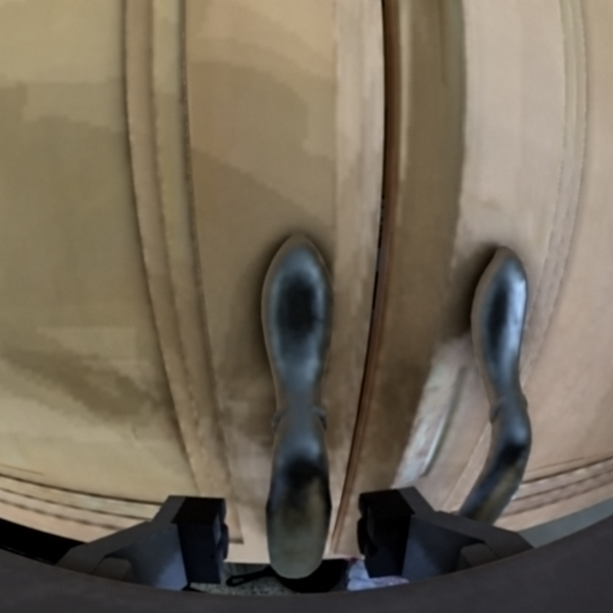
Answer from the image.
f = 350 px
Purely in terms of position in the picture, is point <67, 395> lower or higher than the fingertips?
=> Higher.
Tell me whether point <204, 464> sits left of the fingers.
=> Yes
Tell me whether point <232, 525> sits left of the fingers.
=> Yes
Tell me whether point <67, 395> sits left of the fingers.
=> Yes
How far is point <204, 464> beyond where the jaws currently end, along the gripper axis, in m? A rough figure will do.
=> Approx. 0.03 m.
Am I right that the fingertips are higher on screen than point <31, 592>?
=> Yes.
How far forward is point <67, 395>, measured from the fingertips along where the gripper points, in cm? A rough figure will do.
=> Roughly 2 cm.
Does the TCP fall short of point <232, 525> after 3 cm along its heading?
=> Yes
